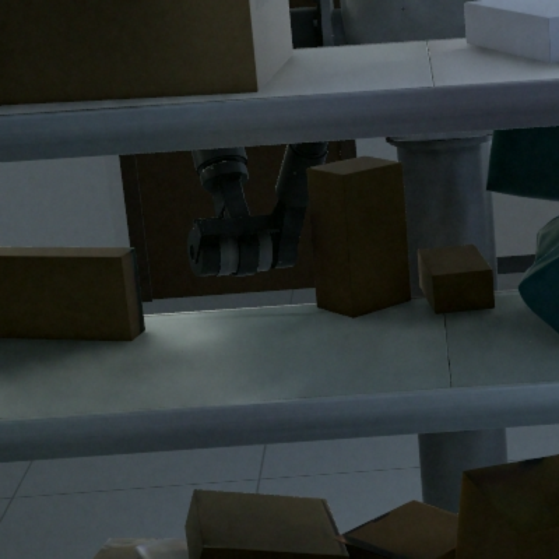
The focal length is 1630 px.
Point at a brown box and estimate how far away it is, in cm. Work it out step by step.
Pixel: (30, 306)
Endpoints: (72, 339), (73, 247)
Size in pixels = √((73 - 72)² + (339 - 247)²) = 92 px
Physical size ≈ 12.4 cm
Depth = focal length × physical size / size in pixels = 1630 × 12.4 / 92 = 219.7 cm
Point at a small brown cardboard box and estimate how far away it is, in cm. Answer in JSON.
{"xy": [466, 267], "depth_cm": 222.3}
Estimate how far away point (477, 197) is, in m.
2.741
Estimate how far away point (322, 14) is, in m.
2.635
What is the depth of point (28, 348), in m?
2.180
